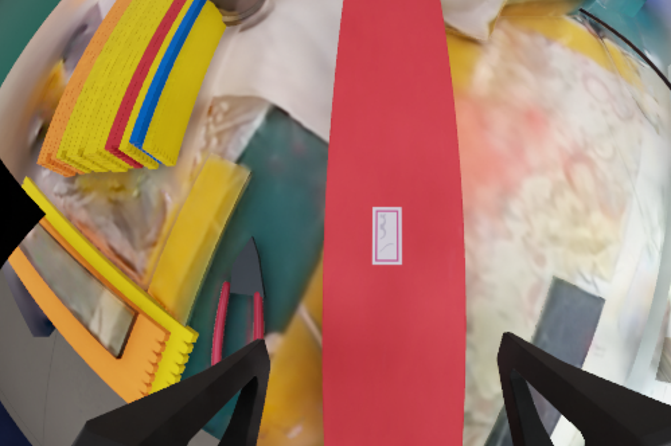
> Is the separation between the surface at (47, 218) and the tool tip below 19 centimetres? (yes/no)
No.
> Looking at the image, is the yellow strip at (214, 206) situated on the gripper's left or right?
Left.
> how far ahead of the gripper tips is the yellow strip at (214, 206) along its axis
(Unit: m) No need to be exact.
0.12 metres.
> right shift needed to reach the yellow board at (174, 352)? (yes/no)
No.
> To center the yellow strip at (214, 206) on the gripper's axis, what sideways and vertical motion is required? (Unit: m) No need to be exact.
Left: 0.12 metres; up: 0.02 metres.
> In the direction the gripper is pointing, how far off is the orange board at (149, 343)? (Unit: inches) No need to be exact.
2 inches.
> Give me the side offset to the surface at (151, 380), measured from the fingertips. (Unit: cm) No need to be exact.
Left: 17 centimetres.
